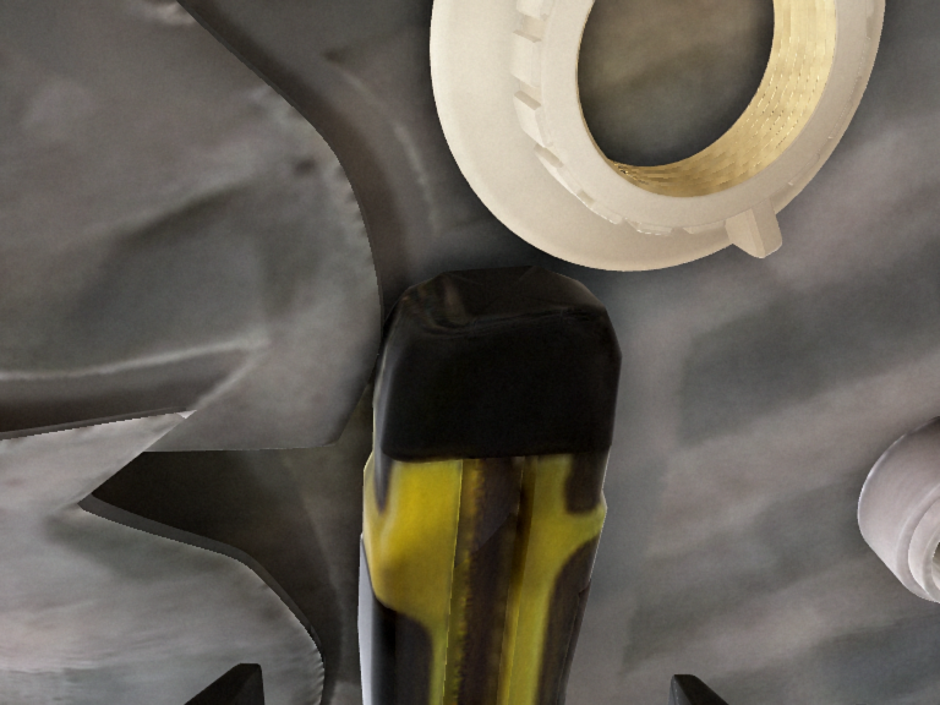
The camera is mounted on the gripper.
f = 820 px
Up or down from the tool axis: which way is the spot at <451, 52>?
up
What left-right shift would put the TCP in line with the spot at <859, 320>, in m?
right 0.063 m
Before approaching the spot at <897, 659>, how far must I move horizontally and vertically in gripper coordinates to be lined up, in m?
right 0.087 m; down 0.035 m
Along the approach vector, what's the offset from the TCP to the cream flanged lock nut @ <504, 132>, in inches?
0.7 in
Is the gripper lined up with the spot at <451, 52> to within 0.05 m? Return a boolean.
false
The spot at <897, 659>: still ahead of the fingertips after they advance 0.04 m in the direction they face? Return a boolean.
true
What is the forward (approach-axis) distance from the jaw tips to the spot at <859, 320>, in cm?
4.1 cm
